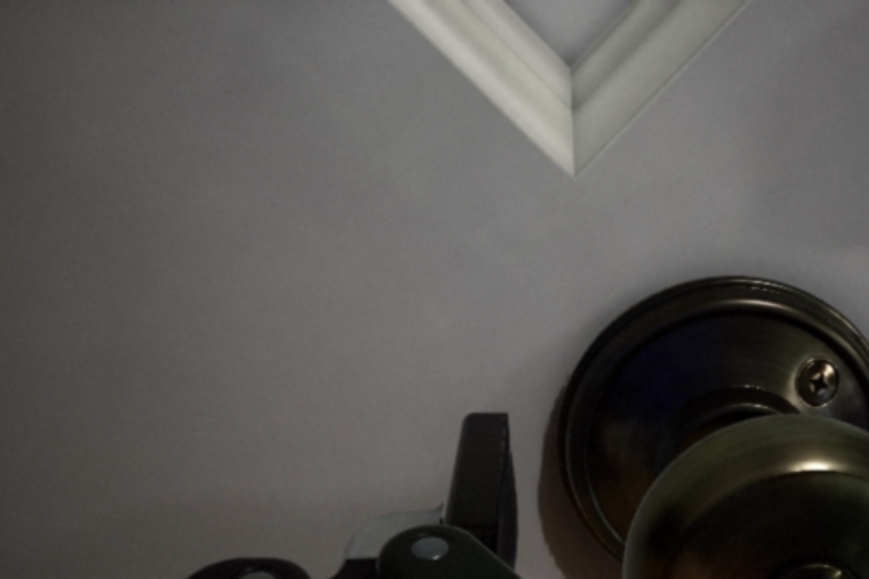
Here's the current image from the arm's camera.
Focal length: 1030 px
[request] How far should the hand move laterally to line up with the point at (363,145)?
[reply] 2.6 inches left
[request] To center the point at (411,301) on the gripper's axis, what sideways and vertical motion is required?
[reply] 2.3 inches left / 0.5 inches up
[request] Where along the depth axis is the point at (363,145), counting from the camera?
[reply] 7.5 inches
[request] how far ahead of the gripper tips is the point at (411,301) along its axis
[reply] 1.4 inches
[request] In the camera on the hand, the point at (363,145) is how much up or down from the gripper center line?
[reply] 1.7 inches up
